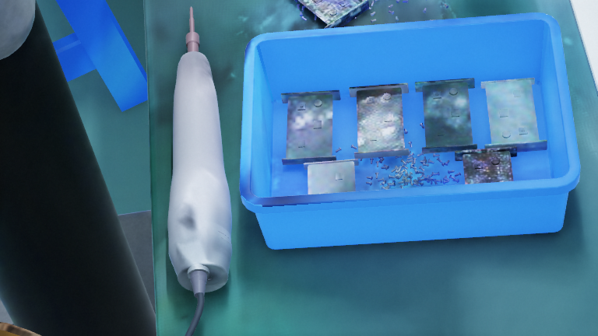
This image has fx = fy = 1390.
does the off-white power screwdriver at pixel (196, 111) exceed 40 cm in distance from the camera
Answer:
Yes
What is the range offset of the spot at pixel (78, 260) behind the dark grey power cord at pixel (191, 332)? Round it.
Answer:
29 cm
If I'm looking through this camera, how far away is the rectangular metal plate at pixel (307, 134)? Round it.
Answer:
104 cm
